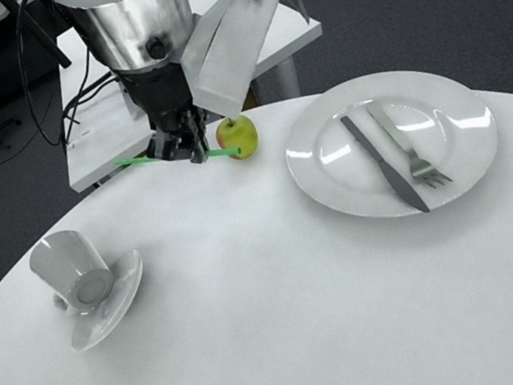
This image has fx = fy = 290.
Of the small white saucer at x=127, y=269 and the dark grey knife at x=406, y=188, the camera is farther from the small white saucer.
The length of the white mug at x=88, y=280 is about thirteen centimetres.
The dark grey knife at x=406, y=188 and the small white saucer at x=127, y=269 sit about forty centimetres from each other.
